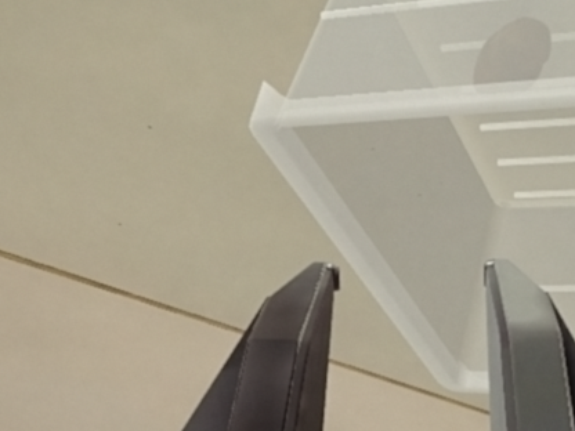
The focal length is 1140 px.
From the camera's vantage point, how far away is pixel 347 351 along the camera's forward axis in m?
0.352

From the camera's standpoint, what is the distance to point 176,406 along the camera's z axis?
1.406 ft

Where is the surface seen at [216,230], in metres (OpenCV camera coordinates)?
(-0.018, 0.004, 0.306)

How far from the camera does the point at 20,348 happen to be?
0.414 m

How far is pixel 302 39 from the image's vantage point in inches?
8.96

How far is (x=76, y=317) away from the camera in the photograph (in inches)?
14.83

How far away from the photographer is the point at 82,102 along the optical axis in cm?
26.8

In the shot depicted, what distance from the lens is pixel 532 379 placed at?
0.132 meters

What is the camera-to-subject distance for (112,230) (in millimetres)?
320

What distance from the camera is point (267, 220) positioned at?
29.4 centimetres

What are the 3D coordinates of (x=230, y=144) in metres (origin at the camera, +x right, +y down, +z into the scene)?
(-0.013, -0.017, 0.268)
